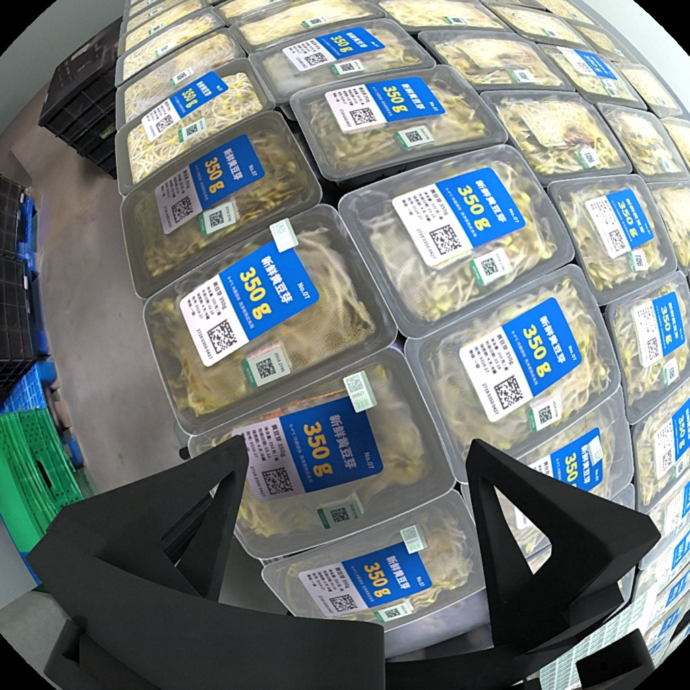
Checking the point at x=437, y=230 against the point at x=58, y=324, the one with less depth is the point at x=437, y=230.
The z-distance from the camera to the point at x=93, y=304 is 44.5 in.
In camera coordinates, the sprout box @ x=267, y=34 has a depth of 9.0 in.
